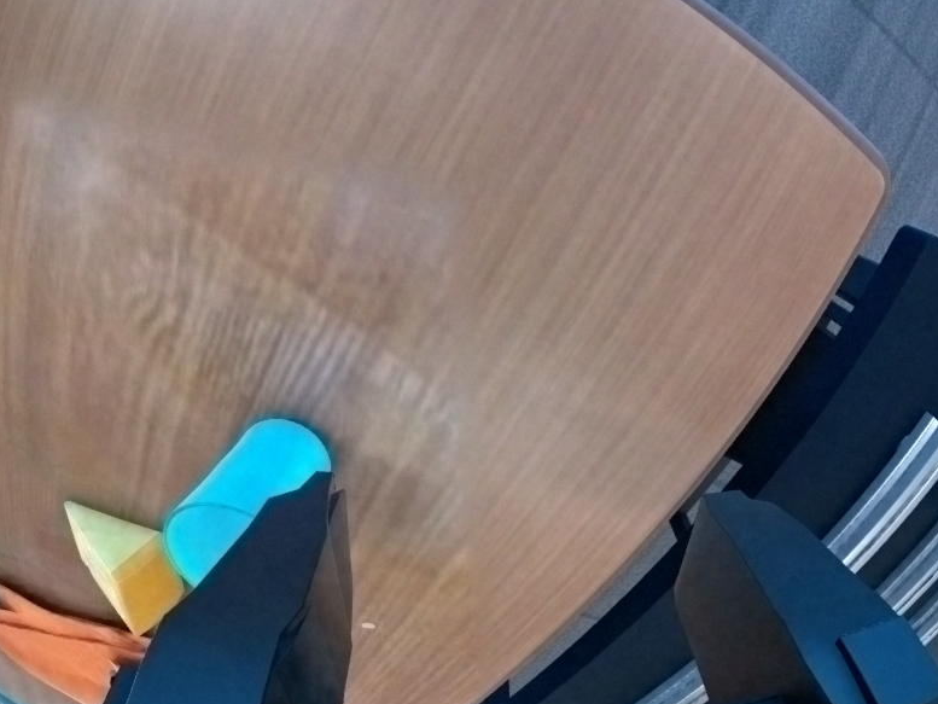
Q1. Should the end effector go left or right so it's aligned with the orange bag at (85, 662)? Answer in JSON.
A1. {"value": "left"}

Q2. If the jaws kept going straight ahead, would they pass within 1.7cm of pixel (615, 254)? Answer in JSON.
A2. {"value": false}

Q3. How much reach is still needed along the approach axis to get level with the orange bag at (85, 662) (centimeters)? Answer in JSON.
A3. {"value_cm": 7.5}

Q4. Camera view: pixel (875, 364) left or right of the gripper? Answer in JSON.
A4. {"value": "right"}

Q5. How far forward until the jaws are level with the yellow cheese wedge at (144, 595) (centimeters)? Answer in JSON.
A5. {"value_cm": 6.1}

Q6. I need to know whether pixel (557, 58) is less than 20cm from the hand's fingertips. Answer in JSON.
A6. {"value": true}

